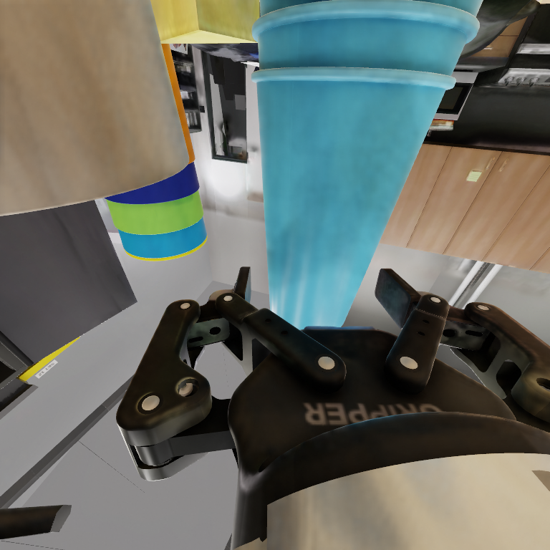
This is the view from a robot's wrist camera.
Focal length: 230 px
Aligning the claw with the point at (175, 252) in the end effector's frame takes 12.7 cm to the left and 1.2 cm down.
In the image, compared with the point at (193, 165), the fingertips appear lower.
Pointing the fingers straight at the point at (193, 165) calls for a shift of 10.4 cm to the left and 6.8 cm up.
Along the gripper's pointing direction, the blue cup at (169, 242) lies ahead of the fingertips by 6.8 cm.
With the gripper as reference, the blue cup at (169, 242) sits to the left.
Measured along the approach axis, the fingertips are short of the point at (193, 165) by 9.6 cm.
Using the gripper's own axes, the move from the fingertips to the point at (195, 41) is 8.1 cm to the left, 14.7 cm up and 6.7 cm forward.
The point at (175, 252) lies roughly 14.6 cm from the fingertips.
